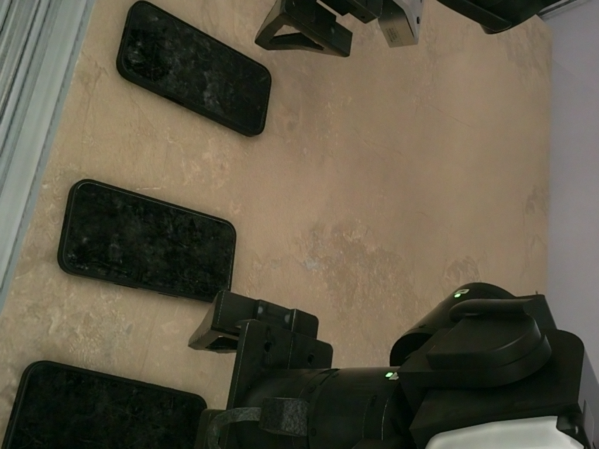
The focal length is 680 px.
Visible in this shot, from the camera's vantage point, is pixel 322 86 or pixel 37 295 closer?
pixel 37 295

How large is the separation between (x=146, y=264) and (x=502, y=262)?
52.6 centimetres

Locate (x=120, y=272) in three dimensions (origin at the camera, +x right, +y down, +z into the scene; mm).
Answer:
(-140, 38, 532)

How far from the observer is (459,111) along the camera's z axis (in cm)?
89.4

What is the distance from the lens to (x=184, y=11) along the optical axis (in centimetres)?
63.1

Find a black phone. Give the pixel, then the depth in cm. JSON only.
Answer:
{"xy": [202, 65], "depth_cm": 61.8}

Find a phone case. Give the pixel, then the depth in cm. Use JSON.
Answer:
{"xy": [192, 107], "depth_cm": 60.6}

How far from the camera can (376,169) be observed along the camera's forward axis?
0.77 meters

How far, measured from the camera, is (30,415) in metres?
0.47

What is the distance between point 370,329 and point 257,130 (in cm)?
24.1

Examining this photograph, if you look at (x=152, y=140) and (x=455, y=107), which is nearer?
(x=152, y=140)

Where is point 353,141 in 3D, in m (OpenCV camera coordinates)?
(0.060, -0.092, 0.751)

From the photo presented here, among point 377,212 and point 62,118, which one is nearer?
point 62,118

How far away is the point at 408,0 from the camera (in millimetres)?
511

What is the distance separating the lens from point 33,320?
495mm

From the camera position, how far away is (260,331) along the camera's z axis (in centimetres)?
37.3

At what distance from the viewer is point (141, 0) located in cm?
58.7

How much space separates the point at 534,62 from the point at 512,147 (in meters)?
0.17

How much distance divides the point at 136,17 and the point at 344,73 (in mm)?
260
